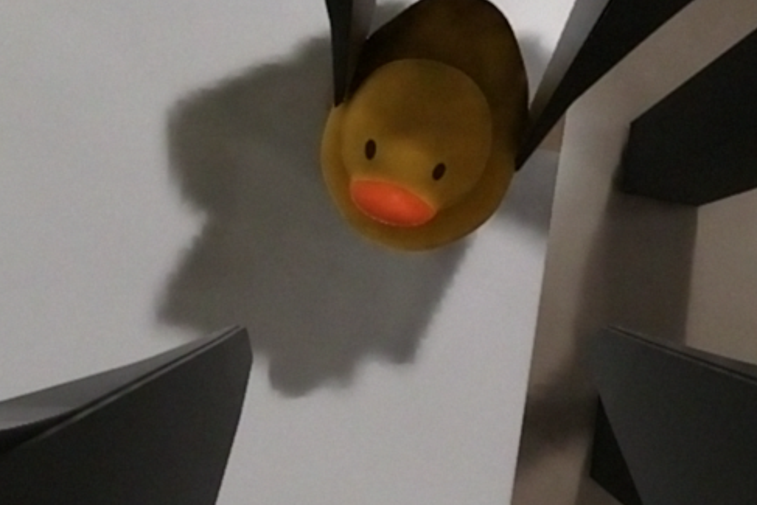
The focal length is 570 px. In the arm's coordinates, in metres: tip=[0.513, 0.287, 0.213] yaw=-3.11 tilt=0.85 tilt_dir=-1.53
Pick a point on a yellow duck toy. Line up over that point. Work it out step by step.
Yellow duck toy: pixel (397, 121)
Spot straight below the gripper: (402, 320)
Gap right in the image: about -0.005 m
Gap up in the image: about 0.057 m
Image right, in the arm's axes = (cos(yaw), sin(yaw)) = (cos(-3.11), sin(-3.11)) = (-1.000, -0.032)
Image up, in the arm's axes = (-sin(yaw), cos(yaw)) = (0.032, -1.000)
Move = gap right * image right + gap up * image up = -0.005 * (-1.000, -0.032) + 0.057 * (0.032, -1.000) = (0.007, -0.057) m
New position = tip + move = (0.513, 0.287) + (0.007, -0.057) = (0.520, 0.230) m
Distance to move = sqrt(0.007^2 + (-0.057)^2) = 0.057 m
Already lined up (within 0.02 m)? 0.057 >= 0.02, so no
